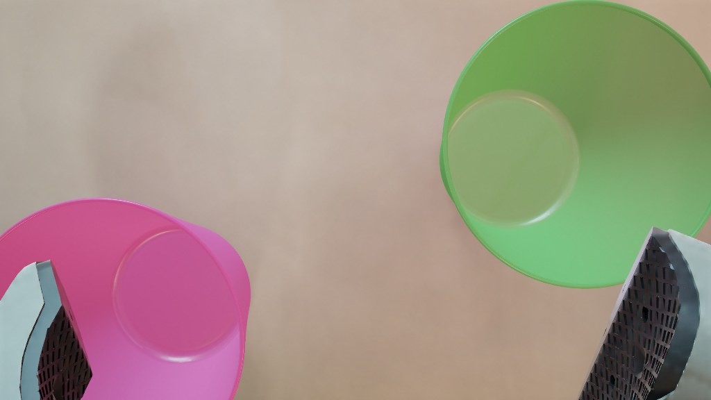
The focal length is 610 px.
<question>What is the depth value of pixel [20, 278]?</question>
<answer>11.0 centimeters.</answer>
<question>Compute the depth of pixel [641, 397] in camera coordinates.</question>
<answer>8.7 centimeters.</answer>
<question>What's the camera's distance to pixel [26, 317]?</question>
<answer>10.3 centimeters.</answer>
<question>Is pixel [684, 328] more distant from the camera than 16 centimeters? True or false?</question>
<answer>False.</answer>
<question>I want to know how far pixel [48, 267] is from the camera.</question>
<answer>11.3 centimeters.</answer>
<question>camera to pixel [82, 369] distance pls</question>
<answer>11.5 centimeters.</answer>
<question>Please compute the straight-line distance between pixel [684, 328] and pixel [641, 397].</question>
<answer>1.3 centimeters.</answer>
